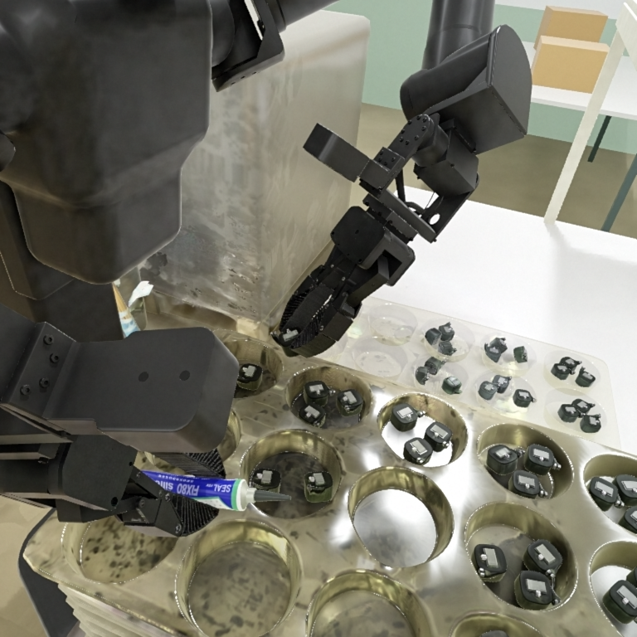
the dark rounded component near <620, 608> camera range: 46 cm
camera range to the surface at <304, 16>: 68 cm
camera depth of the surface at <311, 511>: 53 cm
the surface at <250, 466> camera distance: 56 cm
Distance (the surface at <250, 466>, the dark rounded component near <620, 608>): 38 cm
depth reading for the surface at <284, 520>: 49 cm
